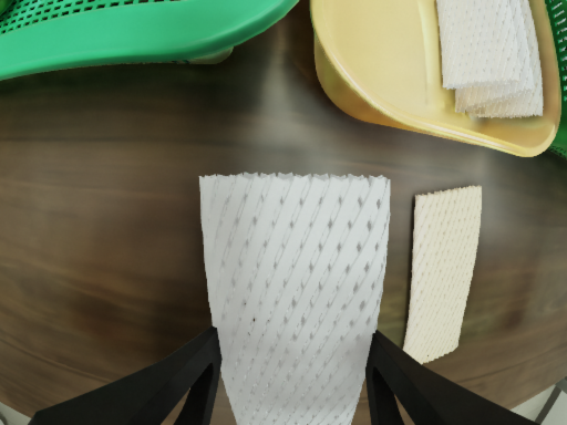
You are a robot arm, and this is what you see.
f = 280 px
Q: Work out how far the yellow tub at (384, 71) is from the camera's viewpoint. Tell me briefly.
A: 15.9 cm or so.
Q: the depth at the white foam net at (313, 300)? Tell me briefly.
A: Looks like 8.8 cm.
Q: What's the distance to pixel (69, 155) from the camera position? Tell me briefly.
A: 15.3 cm or so.
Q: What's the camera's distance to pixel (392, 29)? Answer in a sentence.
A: Its depth is about 15.4 cm.
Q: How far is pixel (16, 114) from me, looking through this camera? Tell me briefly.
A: 14.3 cm or so.
